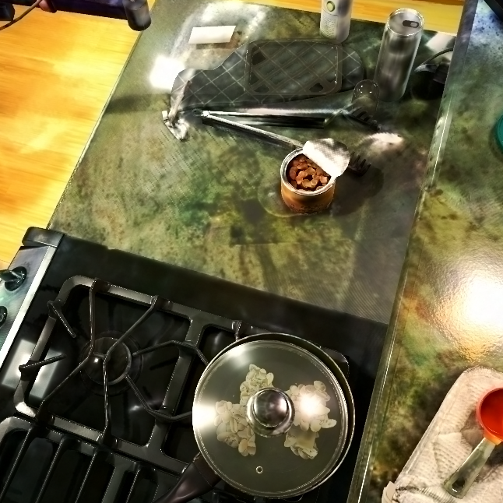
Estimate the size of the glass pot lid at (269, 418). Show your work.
Physical size: about 19.2 cm
Opposite edges: (213, 362), (327, 475)
Apparent size = sqrt((327 - 213)^2 + (475 - 362)^2) = 161 px
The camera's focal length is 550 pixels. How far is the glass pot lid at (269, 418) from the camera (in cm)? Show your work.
Depth = focal length * physical size / apparent size = 550 * 19.2 / 161 = 65.6 cm
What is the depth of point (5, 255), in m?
1.984
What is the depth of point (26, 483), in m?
0.785
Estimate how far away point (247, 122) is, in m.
0.960
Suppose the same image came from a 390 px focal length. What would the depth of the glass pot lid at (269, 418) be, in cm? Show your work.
Depth = focal length * physical size / apparent size = 390 * 19.2 / 161 = 46.5 cm
